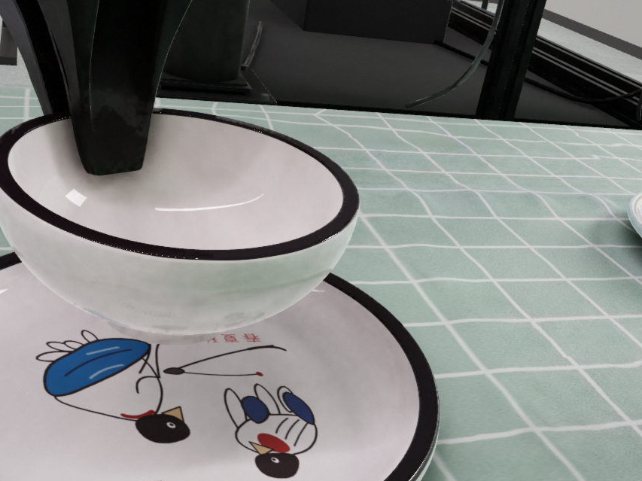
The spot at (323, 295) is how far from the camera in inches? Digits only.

13.2

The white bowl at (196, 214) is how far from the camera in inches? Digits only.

11.4

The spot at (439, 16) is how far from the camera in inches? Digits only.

47.0

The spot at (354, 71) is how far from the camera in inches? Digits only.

38.1

